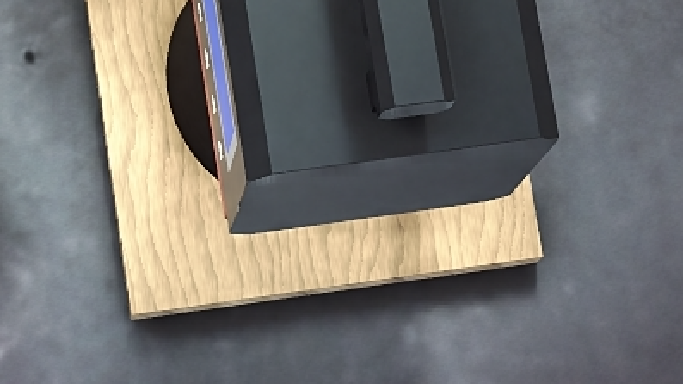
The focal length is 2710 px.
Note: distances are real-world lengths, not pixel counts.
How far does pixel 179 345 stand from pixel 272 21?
0.21 m

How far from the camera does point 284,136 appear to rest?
672mm

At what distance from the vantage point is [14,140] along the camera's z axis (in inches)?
34.13

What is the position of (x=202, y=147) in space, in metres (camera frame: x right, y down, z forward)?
(-0.044, -0.014, 0.853)

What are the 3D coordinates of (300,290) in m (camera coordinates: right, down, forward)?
(-0.013, 0.031, 0.853)

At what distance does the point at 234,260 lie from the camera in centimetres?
85.3

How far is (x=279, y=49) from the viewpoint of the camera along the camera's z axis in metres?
0.68

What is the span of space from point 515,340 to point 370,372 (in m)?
0.05

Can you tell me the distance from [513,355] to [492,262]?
32 millimetres

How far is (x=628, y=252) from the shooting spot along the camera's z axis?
0.88 meters

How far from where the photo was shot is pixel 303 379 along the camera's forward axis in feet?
2.83

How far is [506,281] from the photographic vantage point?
0.87 meters

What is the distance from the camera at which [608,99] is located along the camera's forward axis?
34.97 inches

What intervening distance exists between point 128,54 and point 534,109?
218 mm

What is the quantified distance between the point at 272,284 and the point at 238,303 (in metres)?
0.01

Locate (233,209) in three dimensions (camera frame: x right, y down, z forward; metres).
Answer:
(-0.029, 0.005, 0.727)

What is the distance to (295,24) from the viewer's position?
2.222 ft
